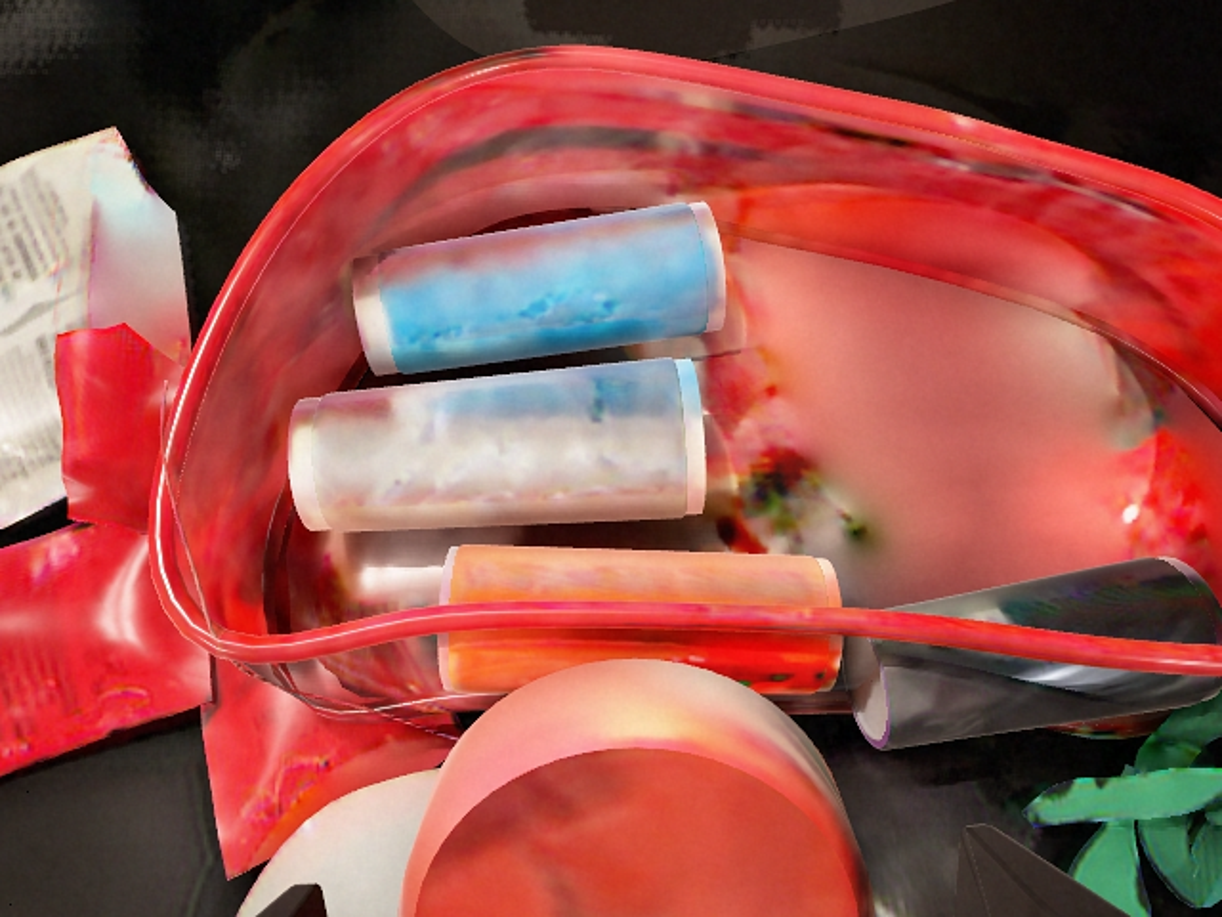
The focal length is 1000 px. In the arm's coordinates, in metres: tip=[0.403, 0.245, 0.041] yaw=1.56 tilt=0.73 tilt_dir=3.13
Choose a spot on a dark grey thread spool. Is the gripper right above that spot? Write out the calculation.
Dark grey thread spool: at (915, 696)
Spot straight below the gripper: (641, 891)
Error right in the image ≈ 0.036 m
Error up in the image ≈ 0.022 m
Image right, in the arm's axes = (cos(yaw), sin(yaw)) = (cos(1.56), sin(1.56)) = (0.011, 1.000)
Image up, in the arm's axes = (-sin(yaw), cos(yaw)) = (-1.000, 0.011)
Move = error right × image right + error up × image up = 0.036 × (0.011, 1.000) + 0.022 × (-1.000, 0.011) = (-0.022, 0.036) m
Target = tip + move = (0.403, 0.245) + (-0.022, 0.036) = (0.381, 0.281) m
Length of the move = √((-0.022)² + 0.036²) = 0.042 m
Lined up (within 0.02 m)? 0.042 ≥ 0.02, so no
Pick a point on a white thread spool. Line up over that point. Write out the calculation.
White thread spool: at (487, 440)
Spot straight below the gripper: (641, 891)
Error right in the image ≈ -0.017 m
Error up in the image ≈ 0.057 m
Image right, in the arm's axes = (cos(yaw), sin(yaw)) = (cos(1.56), sin(1.56)) = (0.011, 1.000)
Image up, in the arm's axes = (-sin(yaw), cos(yaw)) = (-1.000, 0.011)
Move = error right × image right + error up × image up = -0.017 × (0.011, 1.000) + 0.057 × (-1.000, 0.011) = (-0.057, -0.016) m
Target = tip + move = (0.403, 0.245) + (-0.057, -0.016) = (0.346, 0.229) m
Length of the move = √((-0.057)² + (-0.016)²) = 0.059 m
Lined up already (within 0.02 m)? 0.059 ≥ 0.02, so no
